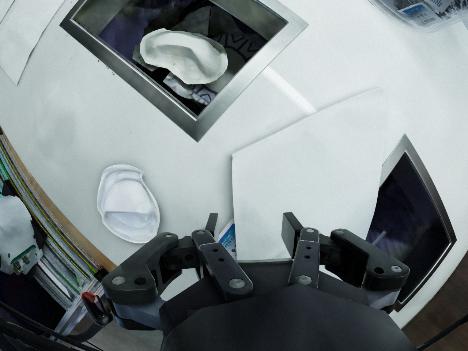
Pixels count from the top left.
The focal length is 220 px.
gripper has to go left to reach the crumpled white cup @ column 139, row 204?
yes
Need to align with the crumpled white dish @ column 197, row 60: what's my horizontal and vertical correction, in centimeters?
left 7.6, up 20.7
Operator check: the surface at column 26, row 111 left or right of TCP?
left
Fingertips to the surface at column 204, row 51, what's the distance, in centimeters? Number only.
29.7
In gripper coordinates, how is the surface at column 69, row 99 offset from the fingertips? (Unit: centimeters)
left 22.5, up 12.9, forward 5.8
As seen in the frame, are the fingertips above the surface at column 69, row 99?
no
